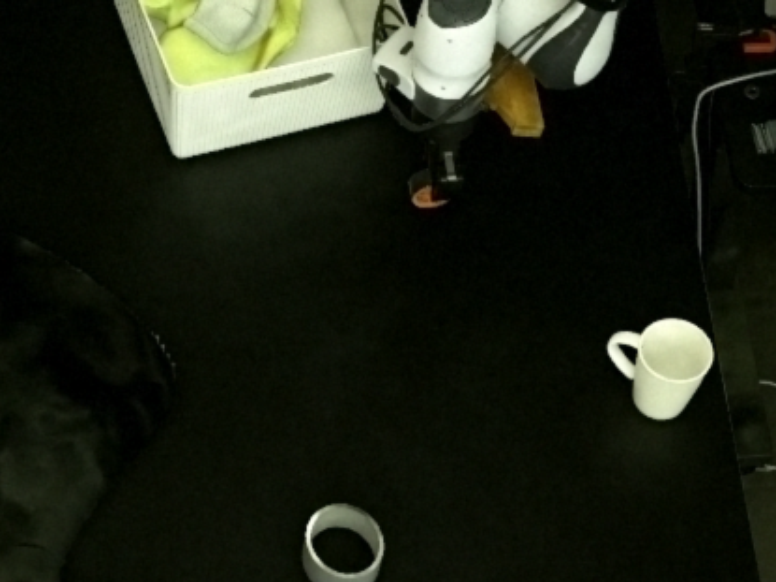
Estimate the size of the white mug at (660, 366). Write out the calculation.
Physical size ≈ 9.7 cm
Edges: (634, 380), (710, 341)
Size in the image = sqrt((710 - 634)^2 + (380 - 341)^2) = 85 px
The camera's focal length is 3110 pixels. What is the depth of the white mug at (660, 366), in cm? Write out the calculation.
Distance from the camera = focal length * physical size / size in the image = 3110 * 9.7 / 85 = 354.9 cm
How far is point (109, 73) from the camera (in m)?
3.745
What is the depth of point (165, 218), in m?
3.647
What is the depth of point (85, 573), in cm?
342.0
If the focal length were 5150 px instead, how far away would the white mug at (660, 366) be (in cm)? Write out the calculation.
Distance from the camera = focal length * physical size / size in the image = 5150 * 9.7 / 85 = 587.7 cm
